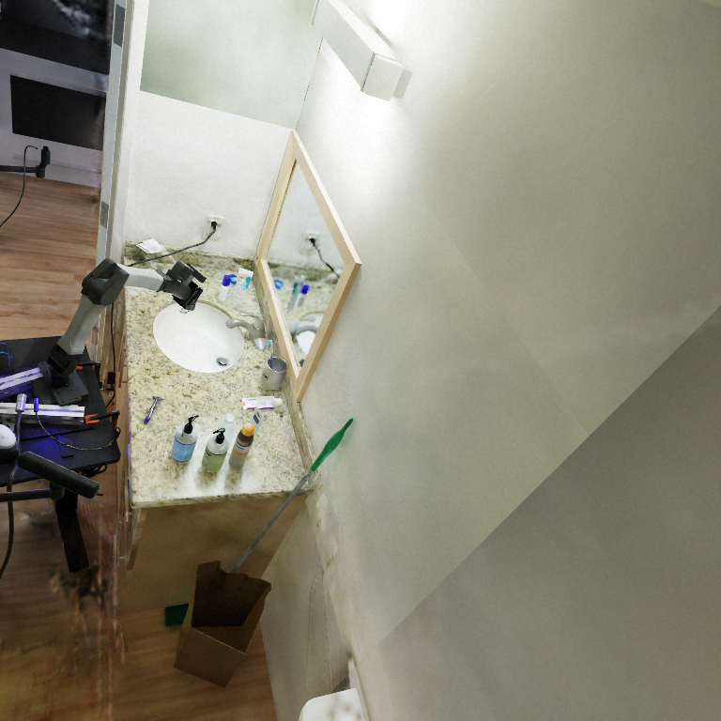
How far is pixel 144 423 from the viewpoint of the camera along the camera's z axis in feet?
5.791

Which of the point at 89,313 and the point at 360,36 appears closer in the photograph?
the point at 360,36

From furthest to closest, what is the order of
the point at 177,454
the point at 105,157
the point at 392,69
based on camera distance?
the point at 105,157 > the point at 177,454 > the point at 392,69

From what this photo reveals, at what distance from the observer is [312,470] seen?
5.613ft

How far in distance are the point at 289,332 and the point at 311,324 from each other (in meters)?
0.214

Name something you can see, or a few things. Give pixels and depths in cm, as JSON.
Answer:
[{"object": "green handled pole", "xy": [314, 466], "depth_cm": 169.9}, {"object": "blue soap bottle", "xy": [180, 451], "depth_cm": 167.0}, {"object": "silver cup", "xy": [275, 374], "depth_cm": 200.9}, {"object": "green soap bottle", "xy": [210, 456], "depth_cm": 167.5}]

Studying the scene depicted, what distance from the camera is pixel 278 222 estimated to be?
89.87 inches

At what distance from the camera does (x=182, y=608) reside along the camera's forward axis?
86.43 inches

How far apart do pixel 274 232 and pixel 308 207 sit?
0.374 metres

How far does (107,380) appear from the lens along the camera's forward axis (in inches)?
107.51

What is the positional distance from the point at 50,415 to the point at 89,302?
0.387 m

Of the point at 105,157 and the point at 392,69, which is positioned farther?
the point at 105,157

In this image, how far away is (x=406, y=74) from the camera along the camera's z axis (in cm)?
138.2

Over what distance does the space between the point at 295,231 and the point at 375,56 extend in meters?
0.855

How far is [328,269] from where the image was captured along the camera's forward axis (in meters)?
1.808

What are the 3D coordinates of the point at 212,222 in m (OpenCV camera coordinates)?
(-0.629, -0.589, 2.320)

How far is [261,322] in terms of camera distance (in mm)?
2202

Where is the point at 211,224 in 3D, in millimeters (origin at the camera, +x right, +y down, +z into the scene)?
(-632, -577, 2317)
